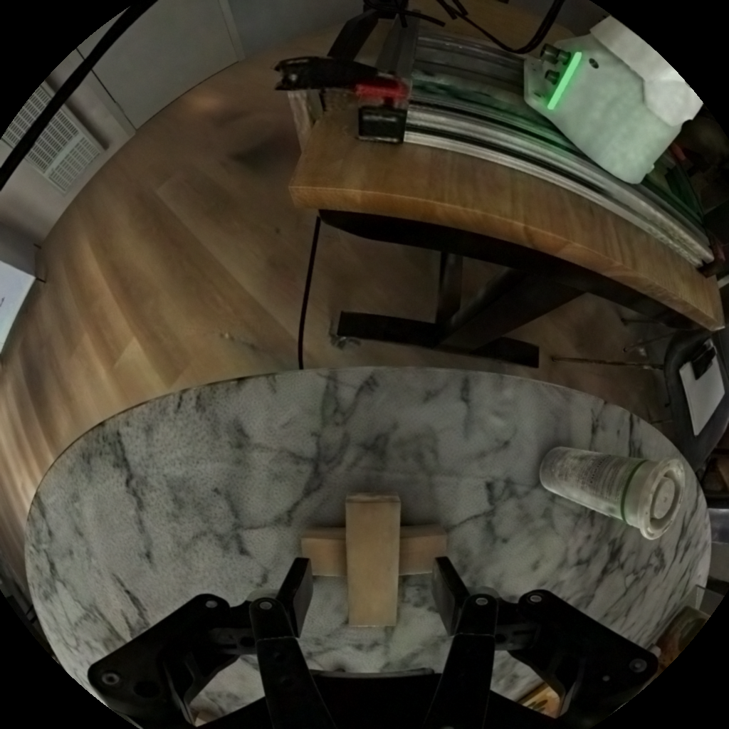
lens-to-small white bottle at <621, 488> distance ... 8 centimeters
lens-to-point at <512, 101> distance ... 23 centimeters
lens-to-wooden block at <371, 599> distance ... 11 centimeters
